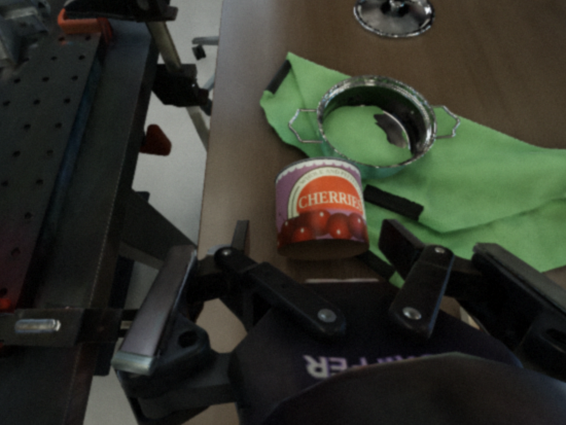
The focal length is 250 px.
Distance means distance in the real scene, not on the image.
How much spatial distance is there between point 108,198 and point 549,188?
1.149 feet

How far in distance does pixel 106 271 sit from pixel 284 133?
7.48 inches

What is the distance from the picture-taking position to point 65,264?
15.8 cm

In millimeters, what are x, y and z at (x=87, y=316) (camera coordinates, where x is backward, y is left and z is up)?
(-117, 97, -52)

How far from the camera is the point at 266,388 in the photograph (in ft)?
0.195

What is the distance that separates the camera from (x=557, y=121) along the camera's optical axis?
0.268 meters

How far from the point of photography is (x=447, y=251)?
0.388 feet

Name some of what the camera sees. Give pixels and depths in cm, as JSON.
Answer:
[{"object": "cherry can", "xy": [318, 210], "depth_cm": 15.4}, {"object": "steel pot lid", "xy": [409, 15], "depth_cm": 32.7}]

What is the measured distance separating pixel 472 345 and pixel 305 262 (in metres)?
0.137

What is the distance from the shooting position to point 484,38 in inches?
12.46

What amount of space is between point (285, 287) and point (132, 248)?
0.322 m

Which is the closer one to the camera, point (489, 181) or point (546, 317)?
point (546, 317)

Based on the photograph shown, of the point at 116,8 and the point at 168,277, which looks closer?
the point at 168,277

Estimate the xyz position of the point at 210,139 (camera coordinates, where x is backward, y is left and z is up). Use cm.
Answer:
(-25.4, 7.5, 7.3)

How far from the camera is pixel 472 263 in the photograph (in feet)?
0.381

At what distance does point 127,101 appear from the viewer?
0.214m

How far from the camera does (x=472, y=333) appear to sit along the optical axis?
3.07 inches

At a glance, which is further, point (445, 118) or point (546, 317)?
point (445, 118)
